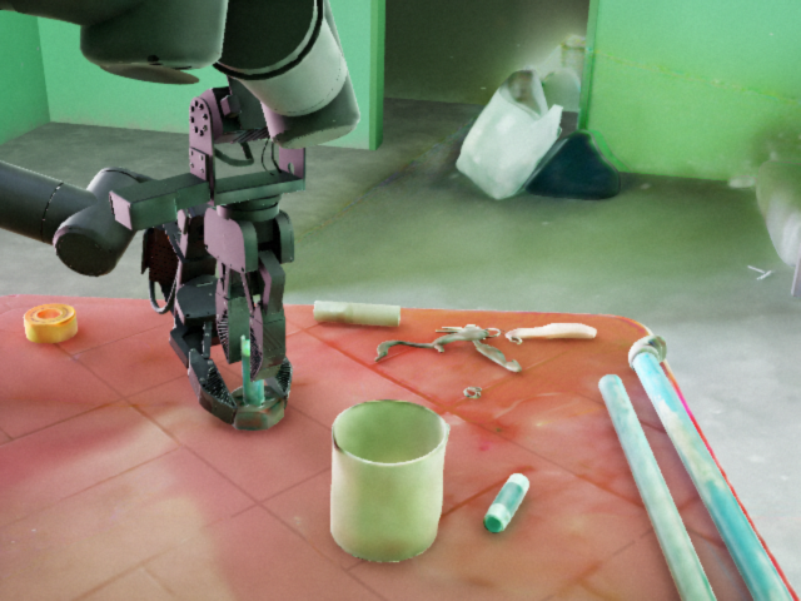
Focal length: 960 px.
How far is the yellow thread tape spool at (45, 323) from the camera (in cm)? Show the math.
Physical span: about 5.8 cm
Opposite edges: (25, 323), (77, 323)
Apparent span = 77 - 25 = 52 px
Distance = focal length * physical span / apparent span = 960 * 5.8 / 52 = 107.1 cm
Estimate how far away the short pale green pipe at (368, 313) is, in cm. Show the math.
Physical span: about 10.6 cm
Opposite edges: (314, 310), (400, 316)
Apparent span = sqrt((400 - 314)^2 + (316 - 310)^2) = 86 px
Distance = focal length * physical span / apparent span = 960 * 10.6 / 86 = 118.3 cm
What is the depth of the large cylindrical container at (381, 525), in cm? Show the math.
Physical span: about 13.7 cm
Opposite edges: (388, 562), (391, 399)
Apparent span = sqrt((391 - 388)^2 + (562 - 399)^2) = 163 px
Distance = focal length * physical span / apparent span = 960 * 13.7 / 163 = 80.7 cm
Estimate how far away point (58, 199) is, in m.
1.084
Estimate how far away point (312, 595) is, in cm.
76.3
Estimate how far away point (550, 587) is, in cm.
77.8
